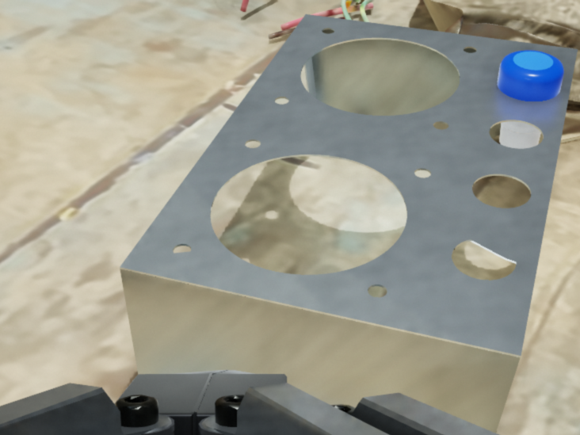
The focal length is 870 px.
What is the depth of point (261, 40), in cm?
55.5
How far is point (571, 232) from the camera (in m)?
0.401
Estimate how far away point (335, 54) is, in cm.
45.1
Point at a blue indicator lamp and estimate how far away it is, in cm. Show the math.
Position in the image: (514, 82)
Endpoints: (498, 76), (563, 76)
Apparent size = 563 - 498 = 65 px
Actual size: about 2.7 cm
Distance from the camera = focal length * actual size / apparent size = 870 * 2.7 / 65 = 36.1 cm
